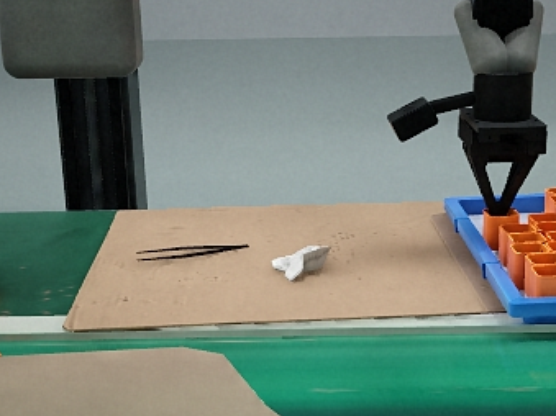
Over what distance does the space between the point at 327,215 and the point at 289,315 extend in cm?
32.3

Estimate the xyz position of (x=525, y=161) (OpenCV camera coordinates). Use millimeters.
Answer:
(238, -45, 1050)

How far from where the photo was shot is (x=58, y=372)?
23.30 inches

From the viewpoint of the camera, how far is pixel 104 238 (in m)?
1.187

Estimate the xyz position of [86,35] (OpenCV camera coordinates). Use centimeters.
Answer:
(-23.7, -21.4, 138.7)

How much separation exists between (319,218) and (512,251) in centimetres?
30.5

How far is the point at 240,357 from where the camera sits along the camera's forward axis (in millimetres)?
868

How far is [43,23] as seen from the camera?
1.386 m

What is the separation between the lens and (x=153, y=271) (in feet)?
3.472

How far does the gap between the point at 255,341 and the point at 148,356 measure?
0.300m

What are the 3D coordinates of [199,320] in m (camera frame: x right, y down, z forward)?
(-0.066, 0.095, 0.924)

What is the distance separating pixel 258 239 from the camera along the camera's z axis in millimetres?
1150

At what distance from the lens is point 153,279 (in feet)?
3.392

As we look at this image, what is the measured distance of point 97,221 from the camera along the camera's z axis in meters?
1.251

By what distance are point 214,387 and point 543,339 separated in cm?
40.2

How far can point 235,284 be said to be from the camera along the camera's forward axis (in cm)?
101.2
